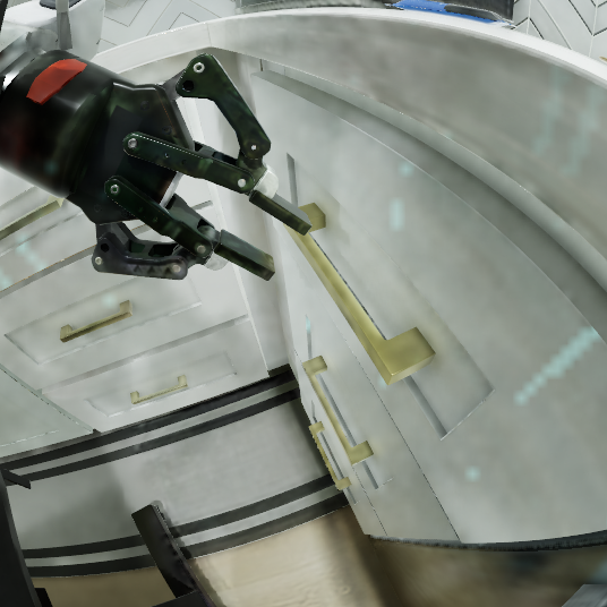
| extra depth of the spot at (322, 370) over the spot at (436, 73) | 0.359 m |
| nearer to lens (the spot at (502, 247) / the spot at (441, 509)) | The spot at (502, 247) |
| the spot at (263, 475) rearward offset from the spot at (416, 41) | 0.739 m |
